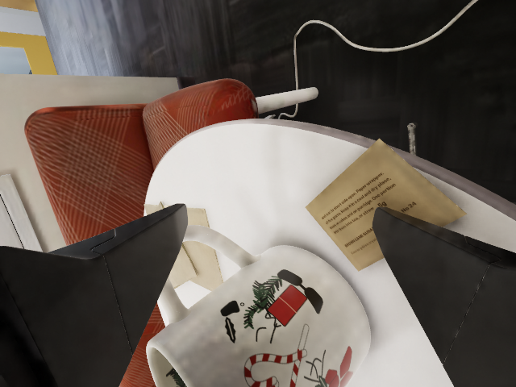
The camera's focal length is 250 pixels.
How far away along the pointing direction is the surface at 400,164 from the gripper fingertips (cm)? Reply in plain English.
The remaining forward travel before the fingers are even with the surface at 400,164 is 1.3cm.

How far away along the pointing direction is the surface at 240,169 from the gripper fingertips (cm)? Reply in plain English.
The remaining forward travel before the fingers are even with the surface at 240,169 is 9.3cm.

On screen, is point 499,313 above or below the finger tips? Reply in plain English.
In the picture, point 499,313 is below the finger tips.

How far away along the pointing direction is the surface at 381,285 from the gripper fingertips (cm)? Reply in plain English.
The remaining forward travel before the fingers are even with the surface at 381,285 is 1.4cm.

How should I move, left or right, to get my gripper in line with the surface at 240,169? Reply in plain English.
In the photo, the surface at 240,169 is found to the left of the gripper.

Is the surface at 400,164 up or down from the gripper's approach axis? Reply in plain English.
In gripper coordinates, pointing straight at the surface at 400,164 requires the gripper to move up.

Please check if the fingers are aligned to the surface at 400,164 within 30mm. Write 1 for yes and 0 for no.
0

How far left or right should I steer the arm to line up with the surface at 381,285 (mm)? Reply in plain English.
The off-center distance of the surface at 381,285 from the gripper centerline is 62mm to the right.

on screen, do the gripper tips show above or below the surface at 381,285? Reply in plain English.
The gripper tips appear above the surface at 381,285 in the photo.

